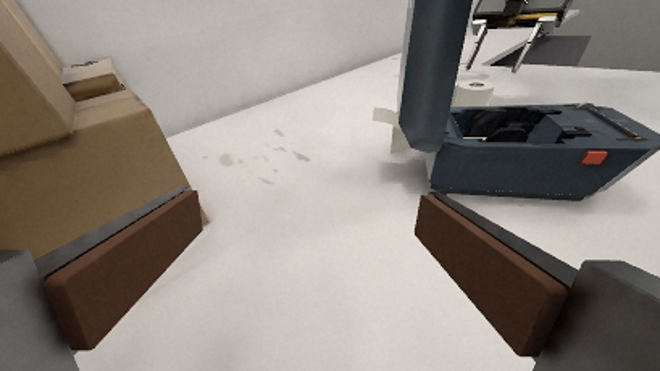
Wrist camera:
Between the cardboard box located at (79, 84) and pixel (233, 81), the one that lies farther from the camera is pixel (233, 81).
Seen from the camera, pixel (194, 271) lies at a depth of 0.295 meters.
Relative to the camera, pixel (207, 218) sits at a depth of 0.365 meters.
